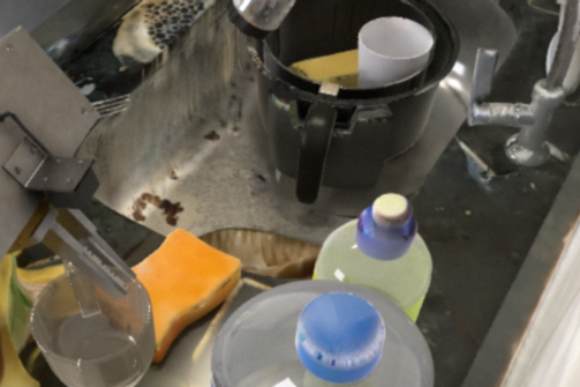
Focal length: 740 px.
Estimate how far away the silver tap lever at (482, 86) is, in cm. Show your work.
True size ≈ 7.1 cm
Endpoints: (477, 124), (488, 48)
Size in the image = √((488 - 477)² + (124 - 48)²) = 77 px
Distance from the camera = focal length × true size / size in the image = 740 × 7.1 / 77 = 68.2 cm
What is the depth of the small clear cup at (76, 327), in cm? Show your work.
True size ≈ 8.1 cm
Endpoints: (30, 321), (155, 339)
Size in the image = √((155 - 30)² + (339 - 321)²) = 126 px
Distance from the camera = focal length × true size / size in the image = 740 × 8.1 / 126 = 47.6 cm
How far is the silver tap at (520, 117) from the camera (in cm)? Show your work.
True size ≈ 6.0 cm
Endpoints: (490, 109), (551, 126)
Size in the image = √((551 - 490)² + (126 - 109)²) = 63 px
Distance from the camera = focal length × true size / size in the image = 740 × 6.0 / 63 = 70.5 cm
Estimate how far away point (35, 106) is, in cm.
45.0
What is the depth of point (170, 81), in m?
0.88
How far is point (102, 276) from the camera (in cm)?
48.5
